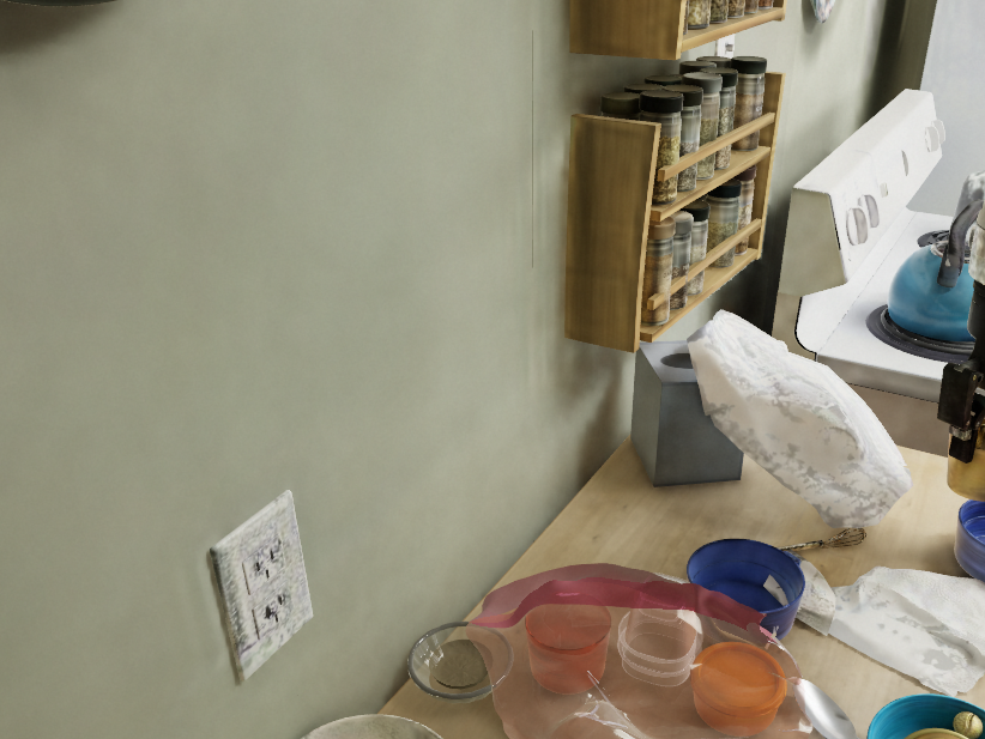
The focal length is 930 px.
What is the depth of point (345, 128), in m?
0.592
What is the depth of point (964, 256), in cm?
133.6
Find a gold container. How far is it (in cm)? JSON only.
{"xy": [982, 482], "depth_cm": 89.7}
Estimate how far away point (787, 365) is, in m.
1.036
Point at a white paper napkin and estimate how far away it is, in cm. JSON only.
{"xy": [948, 615], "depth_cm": 87.3}
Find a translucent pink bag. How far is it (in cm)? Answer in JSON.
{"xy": [638, 654], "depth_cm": 74.0}
